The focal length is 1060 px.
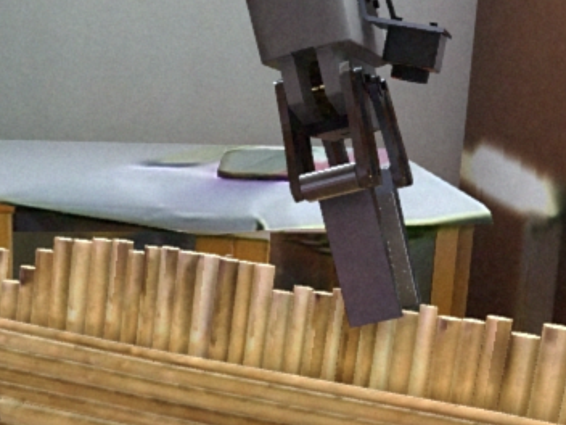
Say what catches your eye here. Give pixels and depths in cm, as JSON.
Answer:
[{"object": "phone", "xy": [267, 161], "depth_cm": 157.2}]

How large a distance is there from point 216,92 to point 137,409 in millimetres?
1317

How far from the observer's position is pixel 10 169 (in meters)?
1.463

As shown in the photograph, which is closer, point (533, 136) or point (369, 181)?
point (369, 181)

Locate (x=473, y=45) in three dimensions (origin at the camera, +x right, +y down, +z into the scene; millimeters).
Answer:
(331, -290, 1824)

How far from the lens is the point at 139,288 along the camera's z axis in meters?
0.506

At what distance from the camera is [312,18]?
0.437 meters

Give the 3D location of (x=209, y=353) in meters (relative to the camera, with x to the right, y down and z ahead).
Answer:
(-0.034, 0.065, 0.493)

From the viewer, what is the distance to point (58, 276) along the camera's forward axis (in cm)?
51.6

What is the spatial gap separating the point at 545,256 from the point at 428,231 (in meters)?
0.239

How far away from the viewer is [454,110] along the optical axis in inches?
74.38

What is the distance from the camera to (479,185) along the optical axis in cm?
178.8

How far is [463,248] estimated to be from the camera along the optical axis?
4.685 feet

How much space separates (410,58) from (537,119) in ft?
3.809

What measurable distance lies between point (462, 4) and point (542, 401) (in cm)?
147.9

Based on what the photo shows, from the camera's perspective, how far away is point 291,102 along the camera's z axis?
443 mm
